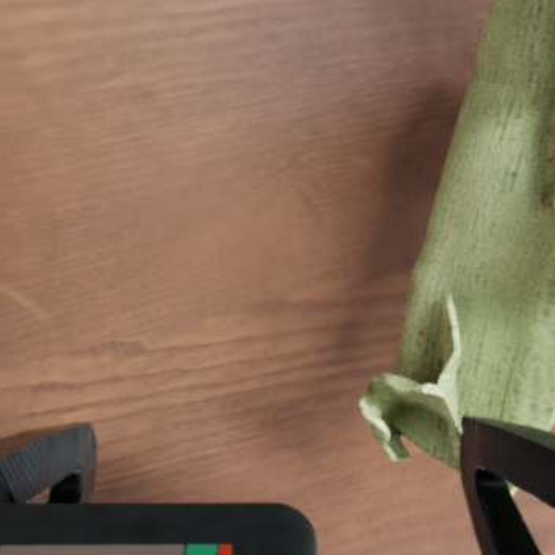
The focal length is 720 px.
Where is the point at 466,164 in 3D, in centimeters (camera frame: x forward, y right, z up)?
(24.8, 6.5, 3.9)

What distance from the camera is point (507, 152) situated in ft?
0.766

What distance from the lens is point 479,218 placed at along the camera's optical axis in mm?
242

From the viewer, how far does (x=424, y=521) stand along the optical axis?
509 mm

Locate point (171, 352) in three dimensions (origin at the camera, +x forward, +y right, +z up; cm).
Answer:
(40.4, -5.8, -4.0)

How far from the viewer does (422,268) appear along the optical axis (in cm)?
26.4

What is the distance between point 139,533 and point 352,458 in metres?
0.392

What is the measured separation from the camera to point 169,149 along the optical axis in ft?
1.168

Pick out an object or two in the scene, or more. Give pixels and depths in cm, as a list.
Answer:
- green cloth (533, 143): 22.6 cm

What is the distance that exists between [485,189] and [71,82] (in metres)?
0.198

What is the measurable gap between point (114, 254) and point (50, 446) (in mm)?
235

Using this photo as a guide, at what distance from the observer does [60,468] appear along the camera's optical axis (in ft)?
0.495

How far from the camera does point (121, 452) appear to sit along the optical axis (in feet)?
1.383

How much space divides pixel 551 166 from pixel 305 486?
30.8 centimetres

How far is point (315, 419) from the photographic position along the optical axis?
44.9cm
